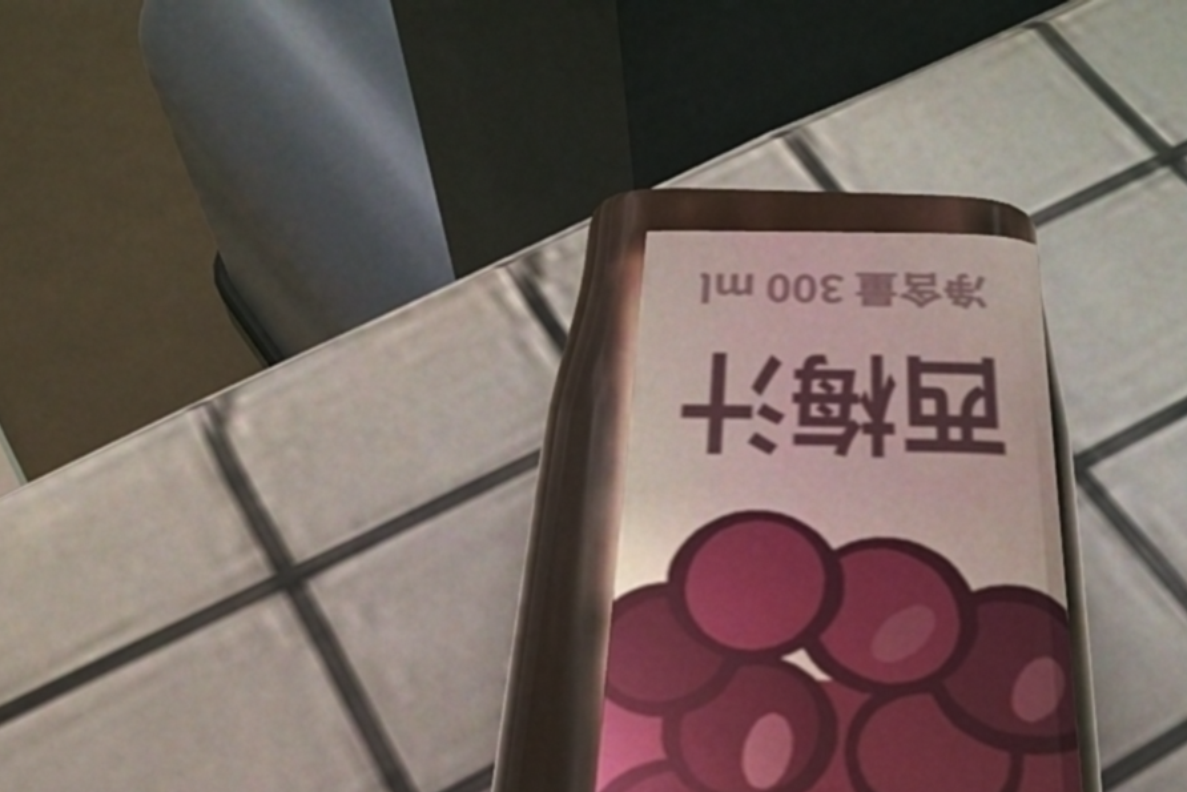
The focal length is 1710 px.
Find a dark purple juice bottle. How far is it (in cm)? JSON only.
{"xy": [864, 430], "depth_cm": 16.1}
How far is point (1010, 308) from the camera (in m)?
0.170
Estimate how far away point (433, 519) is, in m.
0.220
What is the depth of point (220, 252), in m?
0.943
